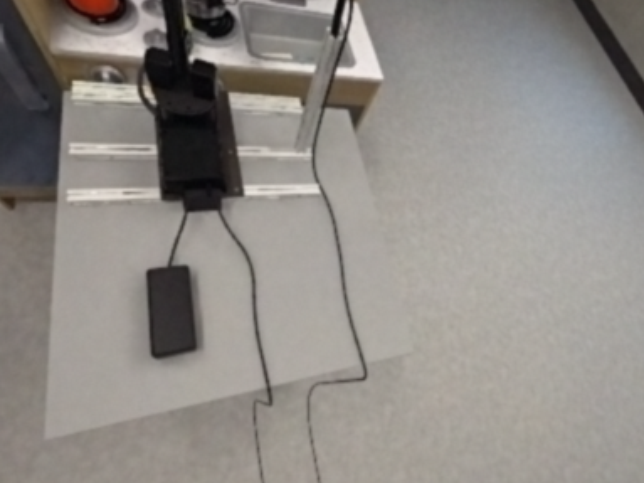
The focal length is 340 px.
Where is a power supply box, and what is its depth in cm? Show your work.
Pixel: (165, 313)
Edges: (166, 267), (174, 356)
Size in the image = √((174 - 166)² + (356 - 267)²) = 89 px
Real size ≈ 12.9 cm
Depth = focal length × real size / size in the image = 340 × 12.9 / 89 = 49.3 cm
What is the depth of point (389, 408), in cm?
116.4
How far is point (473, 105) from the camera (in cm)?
195.1
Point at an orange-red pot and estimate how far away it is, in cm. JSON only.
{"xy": [98, 0], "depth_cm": 62.0}
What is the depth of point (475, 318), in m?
1.410
